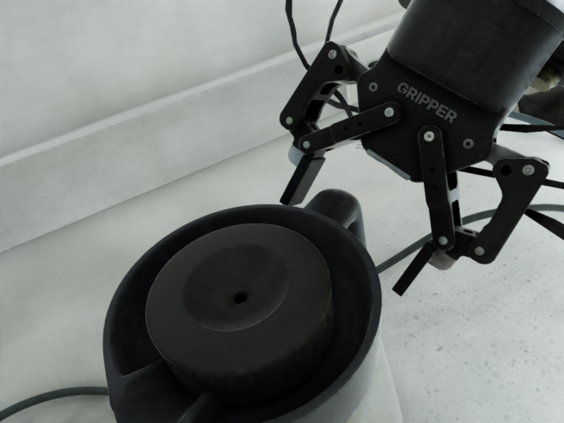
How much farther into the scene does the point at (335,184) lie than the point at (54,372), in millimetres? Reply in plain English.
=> By about 137 mm.
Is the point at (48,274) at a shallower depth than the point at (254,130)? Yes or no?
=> Yes.
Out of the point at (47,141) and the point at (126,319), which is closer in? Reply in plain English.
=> Pretty sure it's the point at (126,319).
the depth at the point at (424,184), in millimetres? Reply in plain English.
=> 247 mm from the camera.
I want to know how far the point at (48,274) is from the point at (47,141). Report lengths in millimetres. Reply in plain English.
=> Best guess: 150 mm.
